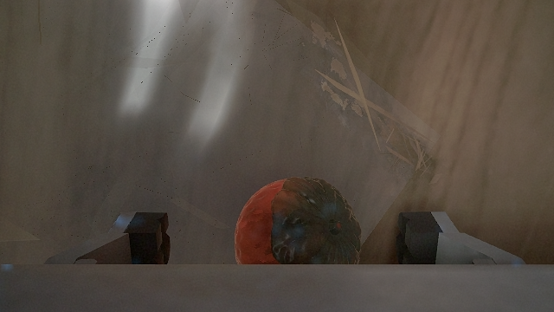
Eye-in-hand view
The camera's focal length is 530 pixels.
[INFO] deeper of point column 460, row 101 and point column 287, row 262: point column 460, row 101
[INFO] camera-to-point column 552, row 152 distance: 19.5 centimeters
[INFO] point column 469, row 148 depth: 19.5 centimeters
[INFO] direct distance point column 552, row 152–point column 287, row 262: 10.9 centimeters
